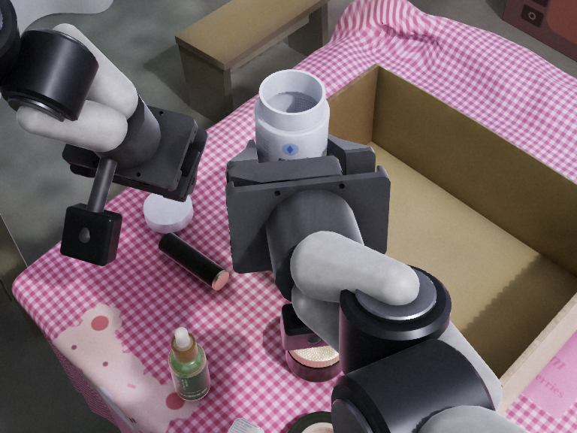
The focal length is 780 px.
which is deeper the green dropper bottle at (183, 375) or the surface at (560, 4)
surface at (560, 4)

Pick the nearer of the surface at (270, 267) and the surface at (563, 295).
surface at (270, 267)

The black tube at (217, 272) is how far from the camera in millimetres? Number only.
723

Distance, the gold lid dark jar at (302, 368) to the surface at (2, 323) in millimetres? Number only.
717

